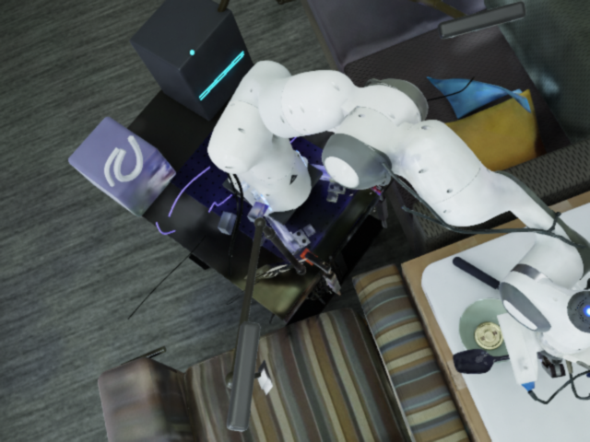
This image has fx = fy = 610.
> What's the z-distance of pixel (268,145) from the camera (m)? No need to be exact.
1.3
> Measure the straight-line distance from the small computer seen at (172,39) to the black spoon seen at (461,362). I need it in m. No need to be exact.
1.0
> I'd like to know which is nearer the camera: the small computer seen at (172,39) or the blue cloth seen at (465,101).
small computer
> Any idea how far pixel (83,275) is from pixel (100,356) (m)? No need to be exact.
0.4
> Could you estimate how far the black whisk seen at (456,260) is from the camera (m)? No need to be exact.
1.5
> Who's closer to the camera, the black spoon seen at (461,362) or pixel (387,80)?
pixel (387,80)
